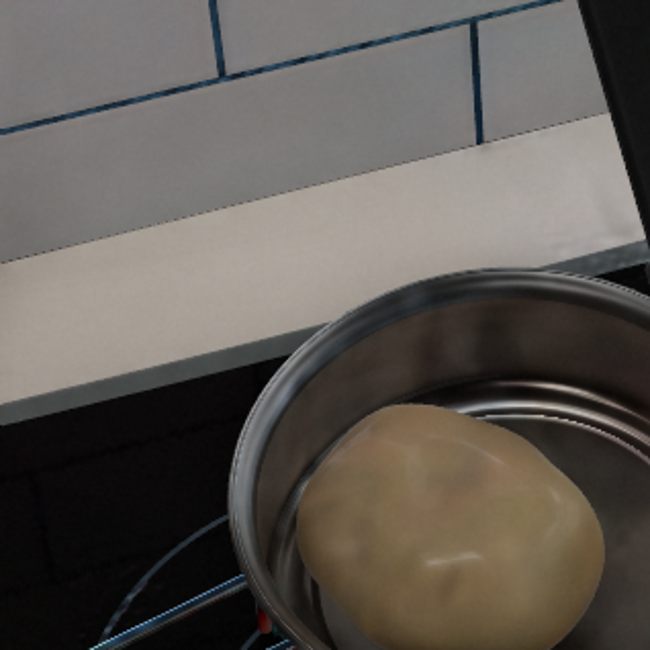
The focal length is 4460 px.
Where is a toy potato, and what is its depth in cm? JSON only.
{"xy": [434, 526], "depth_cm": 77.1}
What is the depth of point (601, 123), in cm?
88.4
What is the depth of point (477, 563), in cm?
76.8
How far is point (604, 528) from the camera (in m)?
0.817
